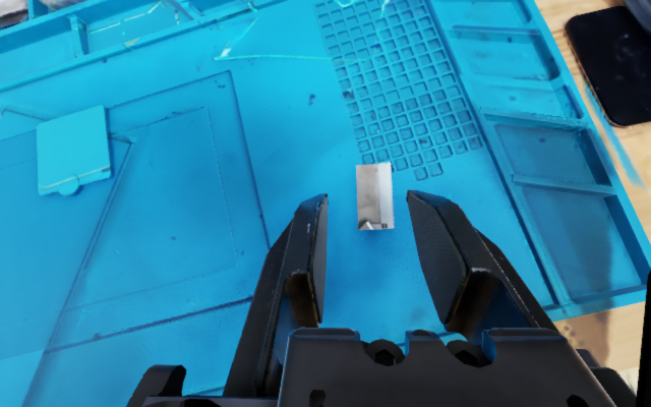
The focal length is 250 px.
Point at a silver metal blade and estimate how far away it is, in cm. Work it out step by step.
Pixel: (378, 174)
Endpoints: (372, 163), (376, 228)
Size in pixels = √((376 - 372)² + (228 - 163)²) = 65 px
Physical size ≈ 3.5 cm
Distance from the camera = focal length · physical size / size in pixels = 250 · 3.5 / 65 = 13.5 cm
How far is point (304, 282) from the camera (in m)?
0.064
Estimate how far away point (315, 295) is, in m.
0.069
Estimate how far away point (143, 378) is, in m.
0.040
